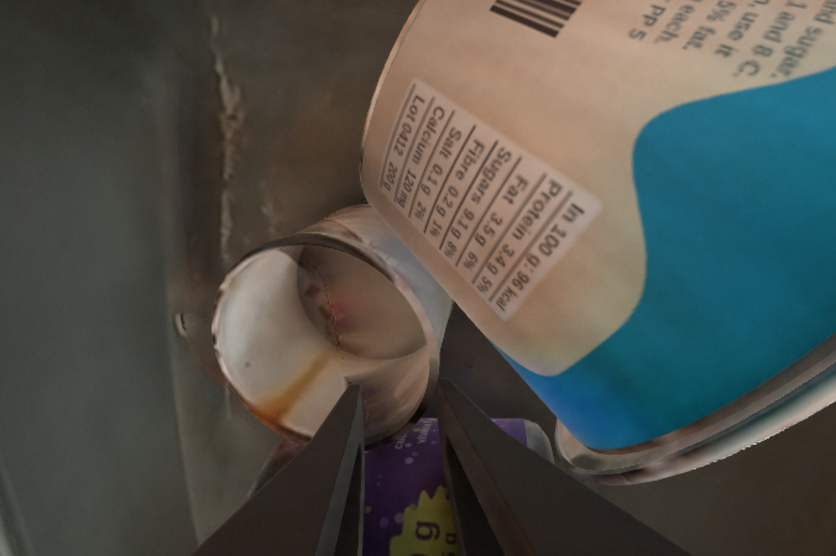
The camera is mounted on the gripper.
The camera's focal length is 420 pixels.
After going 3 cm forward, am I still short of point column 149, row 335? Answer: Yes.
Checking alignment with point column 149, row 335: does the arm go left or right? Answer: left
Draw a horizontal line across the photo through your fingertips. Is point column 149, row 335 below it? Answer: No.
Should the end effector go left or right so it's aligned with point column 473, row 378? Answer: right
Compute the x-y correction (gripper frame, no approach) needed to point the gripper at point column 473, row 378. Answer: Right 3.2 cm / down 2.7 cm.
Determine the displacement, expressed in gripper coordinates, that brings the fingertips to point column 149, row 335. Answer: Left 9.4 cm / down 1.0 cm / forward 5.1 cm.
